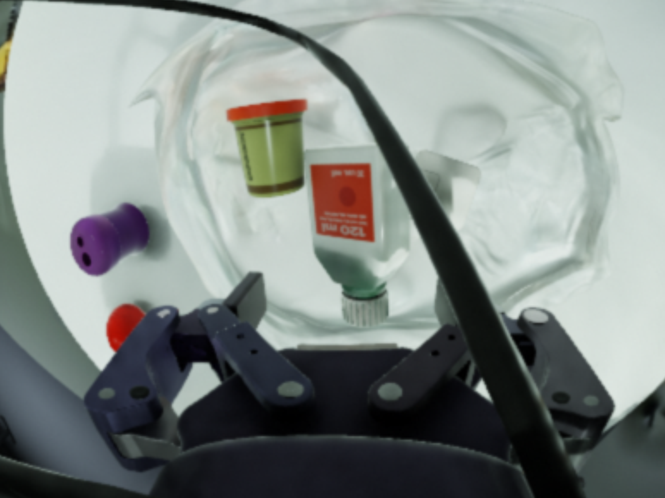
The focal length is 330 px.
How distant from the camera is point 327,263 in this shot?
0.206 metres

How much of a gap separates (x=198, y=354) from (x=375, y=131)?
0.332 feet

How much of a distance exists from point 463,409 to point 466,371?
0.073 ft

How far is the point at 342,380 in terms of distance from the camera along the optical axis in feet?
0.267

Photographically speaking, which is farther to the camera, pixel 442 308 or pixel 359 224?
pixel 359 224

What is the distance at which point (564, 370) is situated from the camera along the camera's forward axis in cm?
7.2

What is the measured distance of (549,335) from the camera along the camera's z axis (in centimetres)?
8.9

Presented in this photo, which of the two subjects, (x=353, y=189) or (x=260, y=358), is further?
(x=353, y=189)

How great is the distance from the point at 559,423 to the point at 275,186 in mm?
175

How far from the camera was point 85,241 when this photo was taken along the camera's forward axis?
18.7cm

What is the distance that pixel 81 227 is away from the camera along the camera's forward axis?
0.186 meters

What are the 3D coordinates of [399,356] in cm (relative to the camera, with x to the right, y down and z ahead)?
(1.9, 3.1, 9.0)

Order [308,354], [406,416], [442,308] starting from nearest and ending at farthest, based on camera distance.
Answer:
1. [406,416]
2. [308,354]
3. [442,308]

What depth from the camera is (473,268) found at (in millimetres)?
41

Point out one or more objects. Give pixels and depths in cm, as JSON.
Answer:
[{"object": "purple cylinder", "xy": [136, 225], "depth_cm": 23.0}, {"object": "white bottle", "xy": [380, 230], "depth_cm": 17.1}, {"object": "yellow tub", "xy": [272, 145], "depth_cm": 17.5}]

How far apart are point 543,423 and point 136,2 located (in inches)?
5.95

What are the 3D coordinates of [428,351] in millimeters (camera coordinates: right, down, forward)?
(26, 28, 83)

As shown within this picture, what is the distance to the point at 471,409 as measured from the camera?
6.8cm
